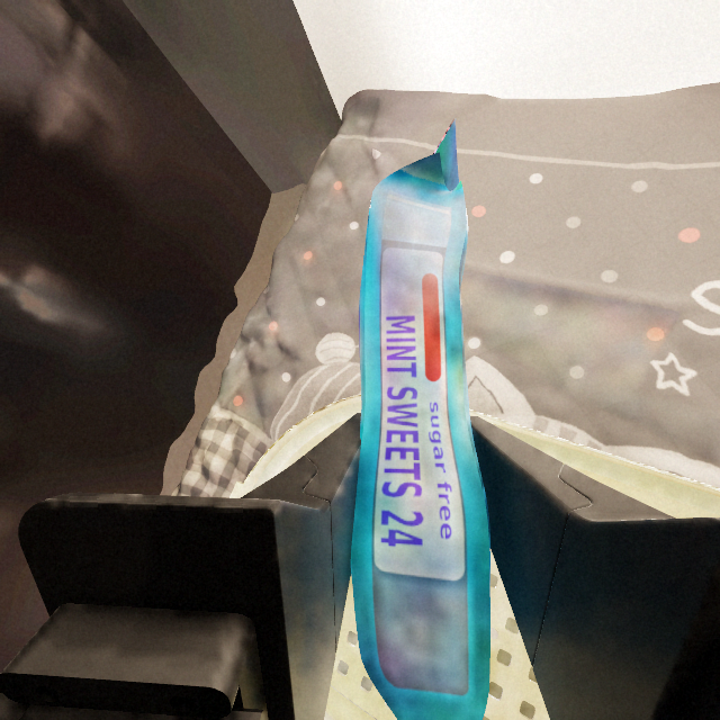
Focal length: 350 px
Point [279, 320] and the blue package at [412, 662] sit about 26.0 cm from each other.
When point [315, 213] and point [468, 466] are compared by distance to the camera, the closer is point [468, 466].
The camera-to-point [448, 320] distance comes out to 8.7 cm.
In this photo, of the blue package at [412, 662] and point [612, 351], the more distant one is point [612, 351].
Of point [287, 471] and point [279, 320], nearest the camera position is point [287, 471].
